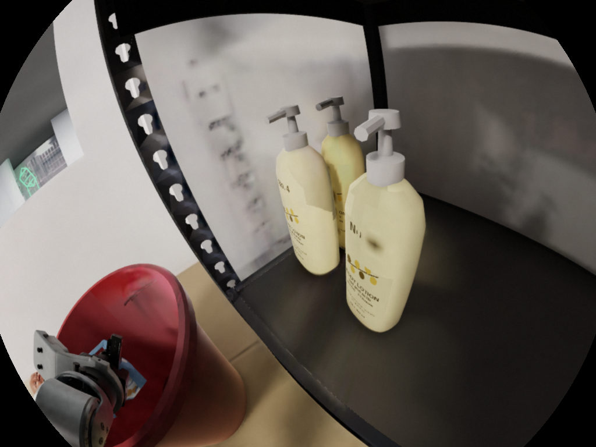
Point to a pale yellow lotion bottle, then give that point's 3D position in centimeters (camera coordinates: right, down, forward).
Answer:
(316, 240), at (2.0, 1.8, 24.1)

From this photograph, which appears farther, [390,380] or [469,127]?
[469,127]

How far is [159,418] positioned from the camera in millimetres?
112

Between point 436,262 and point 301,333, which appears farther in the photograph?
point 436,262

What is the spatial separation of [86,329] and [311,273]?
0.438 m

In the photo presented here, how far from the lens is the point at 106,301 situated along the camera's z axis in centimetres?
28.4

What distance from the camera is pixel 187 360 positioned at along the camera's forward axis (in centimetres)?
16.9

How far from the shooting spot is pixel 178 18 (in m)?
0.116

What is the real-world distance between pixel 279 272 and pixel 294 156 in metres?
0.169

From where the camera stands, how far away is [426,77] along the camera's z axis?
0.326 m

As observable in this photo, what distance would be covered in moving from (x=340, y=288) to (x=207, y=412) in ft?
0.822

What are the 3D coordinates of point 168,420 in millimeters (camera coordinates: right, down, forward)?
(-120, 182, 118)

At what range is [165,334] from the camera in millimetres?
374

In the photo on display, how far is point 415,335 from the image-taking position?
0.623 ft

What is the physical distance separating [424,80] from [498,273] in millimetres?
389

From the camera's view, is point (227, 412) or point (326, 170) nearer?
point (326, 170)

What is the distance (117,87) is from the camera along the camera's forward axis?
0.389 ft

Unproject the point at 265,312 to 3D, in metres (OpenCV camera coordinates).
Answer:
(-0.041, 0.110, 0.253)
